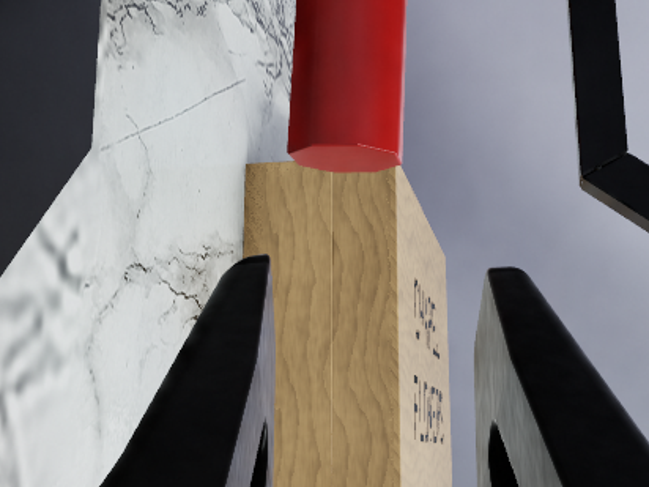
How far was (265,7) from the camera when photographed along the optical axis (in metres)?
0.420

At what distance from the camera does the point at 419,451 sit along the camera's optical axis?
1.312ft

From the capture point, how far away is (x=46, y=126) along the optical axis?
207 mm

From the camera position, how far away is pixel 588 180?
0.124 m

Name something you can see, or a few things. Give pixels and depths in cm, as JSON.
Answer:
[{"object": "pin", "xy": [356, 0], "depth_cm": 13.3}]

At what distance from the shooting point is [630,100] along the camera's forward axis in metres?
0.762

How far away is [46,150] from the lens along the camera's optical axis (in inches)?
8.12

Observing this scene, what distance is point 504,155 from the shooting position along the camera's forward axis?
2.538 feet

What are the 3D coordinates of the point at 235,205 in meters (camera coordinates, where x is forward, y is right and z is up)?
(0.367, -0.033, 0.014)

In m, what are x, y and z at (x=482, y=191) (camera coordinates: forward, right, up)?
(0.772, 0.123, 0.041)

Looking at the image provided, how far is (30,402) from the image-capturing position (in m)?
0.215
